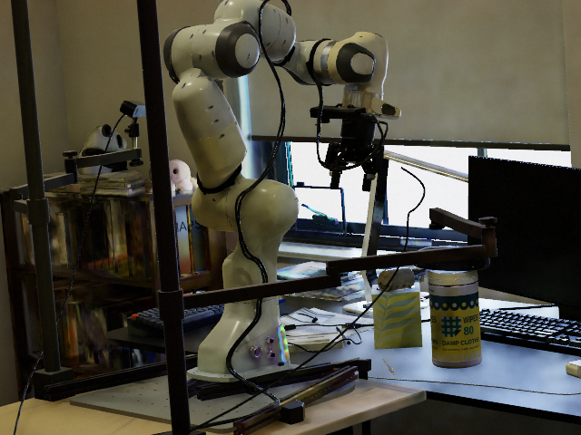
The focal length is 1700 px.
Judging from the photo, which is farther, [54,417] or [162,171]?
[54,417]

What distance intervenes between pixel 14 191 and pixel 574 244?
1220mm

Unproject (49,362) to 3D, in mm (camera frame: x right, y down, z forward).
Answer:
(-497, 298, 3491)

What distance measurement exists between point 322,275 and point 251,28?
1.944ft

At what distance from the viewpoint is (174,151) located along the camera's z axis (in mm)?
5373

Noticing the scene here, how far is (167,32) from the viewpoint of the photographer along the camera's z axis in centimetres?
530.9

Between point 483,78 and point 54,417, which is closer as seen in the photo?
point 54,417

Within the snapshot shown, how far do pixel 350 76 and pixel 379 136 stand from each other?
1180 mm

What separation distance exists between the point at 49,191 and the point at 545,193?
6.839ft

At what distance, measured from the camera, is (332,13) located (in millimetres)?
4861

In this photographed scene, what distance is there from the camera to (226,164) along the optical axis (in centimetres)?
336.9

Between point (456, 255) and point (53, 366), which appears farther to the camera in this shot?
point (53, 366)

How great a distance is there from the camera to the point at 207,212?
11.374 ft

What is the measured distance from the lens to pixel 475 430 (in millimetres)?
4622

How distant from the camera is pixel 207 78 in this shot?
3340 mm

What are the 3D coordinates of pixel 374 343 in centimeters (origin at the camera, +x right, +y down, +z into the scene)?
(19.1, 28.7, 386.9)

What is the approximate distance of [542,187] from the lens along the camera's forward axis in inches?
149.82

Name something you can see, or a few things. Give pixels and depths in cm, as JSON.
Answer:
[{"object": "black keyboard", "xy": [514, 332], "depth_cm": 380.9}, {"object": "white charger block", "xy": [580, 368], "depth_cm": 347.5}, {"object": "book", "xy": [100, 192], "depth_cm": 509.4}, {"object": "white desk lamp", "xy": [373, 239], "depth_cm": 431.8}]
